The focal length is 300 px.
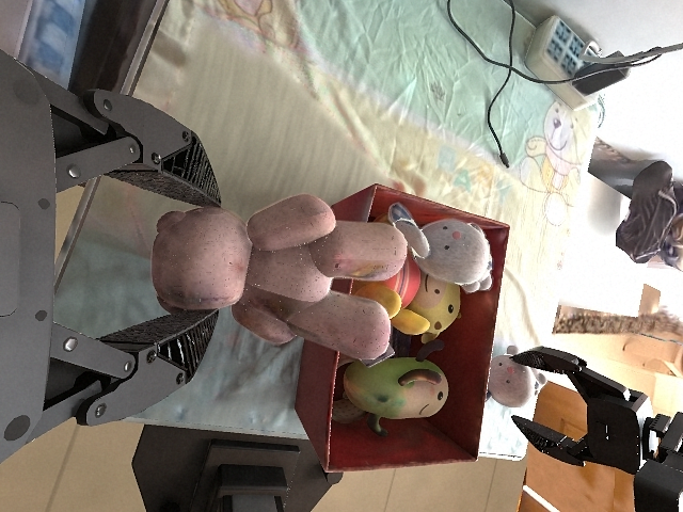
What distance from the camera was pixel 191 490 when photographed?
78.6 centimetres

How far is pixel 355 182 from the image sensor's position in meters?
0.433

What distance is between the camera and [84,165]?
0.088m

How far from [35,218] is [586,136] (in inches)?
32.28

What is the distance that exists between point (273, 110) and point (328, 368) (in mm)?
324

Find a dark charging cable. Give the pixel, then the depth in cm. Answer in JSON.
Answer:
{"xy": [506, 162], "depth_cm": 52.3}

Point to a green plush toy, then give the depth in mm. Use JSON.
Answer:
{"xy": [423, 392], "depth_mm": 349}

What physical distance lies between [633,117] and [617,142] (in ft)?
0.353

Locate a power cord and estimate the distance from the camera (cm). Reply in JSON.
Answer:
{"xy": [619, 60], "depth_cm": 44.3}

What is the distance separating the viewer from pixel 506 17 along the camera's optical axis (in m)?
0.531

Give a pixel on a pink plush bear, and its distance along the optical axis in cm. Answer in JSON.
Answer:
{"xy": [201, 264], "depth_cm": 15.8}

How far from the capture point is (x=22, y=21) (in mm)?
302

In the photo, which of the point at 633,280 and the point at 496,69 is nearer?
the point at 496,69

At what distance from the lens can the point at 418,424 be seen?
419 millimetres

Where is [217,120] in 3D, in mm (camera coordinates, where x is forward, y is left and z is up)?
(367, 152, 166)

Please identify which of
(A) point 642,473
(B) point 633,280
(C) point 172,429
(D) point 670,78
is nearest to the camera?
(A) point 642,473

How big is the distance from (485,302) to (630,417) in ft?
0.648

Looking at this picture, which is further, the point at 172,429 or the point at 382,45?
the point at 172,429

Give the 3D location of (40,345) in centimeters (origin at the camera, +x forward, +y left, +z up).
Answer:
(6.4, 6.4, -1.9)

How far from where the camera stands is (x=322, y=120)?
0.415 meters

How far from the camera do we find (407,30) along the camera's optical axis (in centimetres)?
46.0
